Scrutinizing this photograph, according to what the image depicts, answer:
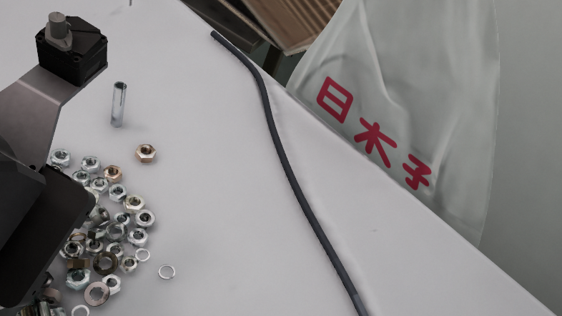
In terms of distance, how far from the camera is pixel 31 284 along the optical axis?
0.233 metres

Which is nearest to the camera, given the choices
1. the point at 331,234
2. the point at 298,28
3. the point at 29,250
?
the point at 29,250

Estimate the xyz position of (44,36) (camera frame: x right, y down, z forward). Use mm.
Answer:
(-117, -60, 247)

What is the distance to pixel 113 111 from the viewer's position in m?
0.439

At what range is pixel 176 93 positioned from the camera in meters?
0.509

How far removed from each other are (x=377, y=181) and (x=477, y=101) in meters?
0.128

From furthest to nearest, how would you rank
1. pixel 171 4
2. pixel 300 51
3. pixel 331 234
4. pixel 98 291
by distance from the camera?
1. pixel 300 51
2. pixel 171 4
3. pixel 331 234
4. pixel 98 291

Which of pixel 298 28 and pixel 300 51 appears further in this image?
pixel 298 28

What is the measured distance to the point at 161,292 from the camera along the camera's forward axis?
0.364m

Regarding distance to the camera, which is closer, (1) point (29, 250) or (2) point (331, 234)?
(1) point (29, 250)

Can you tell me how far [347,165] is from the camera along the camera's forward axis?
521 mm

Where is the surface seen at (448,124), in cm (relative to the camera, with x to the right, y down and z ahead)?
(16.7, -3.4, 48.4)

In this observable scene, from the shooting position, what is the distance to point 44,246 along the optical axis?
237 mm

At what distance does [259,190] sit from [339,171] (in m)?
0.098

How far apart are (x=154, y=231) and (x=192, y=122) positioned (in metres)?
0.134

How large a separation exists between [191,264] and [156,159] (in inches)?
4.33

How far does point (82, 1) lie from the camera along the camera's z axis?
0.559m

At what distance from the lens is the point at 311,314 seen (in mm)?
390

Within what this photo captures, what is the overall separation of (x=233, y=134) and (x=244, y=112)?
3.7 cm

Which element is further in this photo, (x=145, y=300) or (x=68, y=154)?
(x=68, y=154)

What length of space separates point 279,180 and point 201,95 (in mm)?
128

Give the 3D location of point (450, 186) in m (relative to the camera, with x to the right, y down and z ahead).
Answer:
(0.183, 0.030, 0.523)

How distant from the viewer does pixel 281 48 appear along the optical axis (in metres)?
0.687
